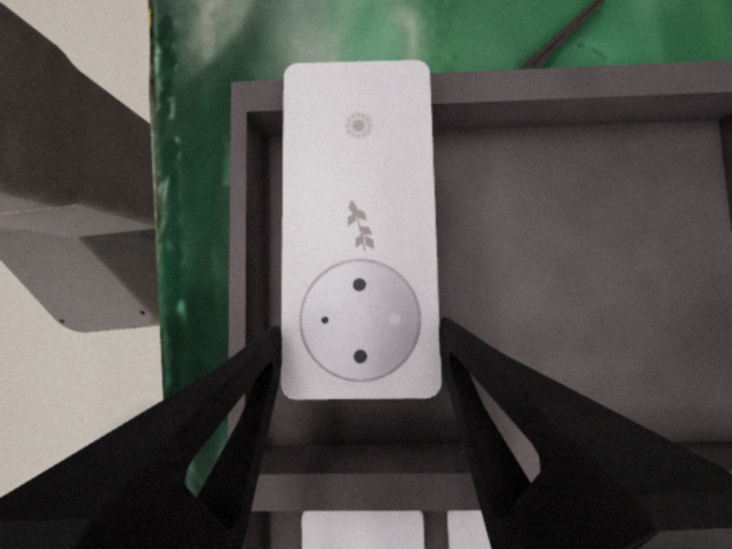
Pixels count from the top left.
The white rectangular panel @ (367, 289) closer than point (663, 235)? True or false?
True.
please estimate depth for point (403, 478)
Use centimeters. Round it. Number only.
13
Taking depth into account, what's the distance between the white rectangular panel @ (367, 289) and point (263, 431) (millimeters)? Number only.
67
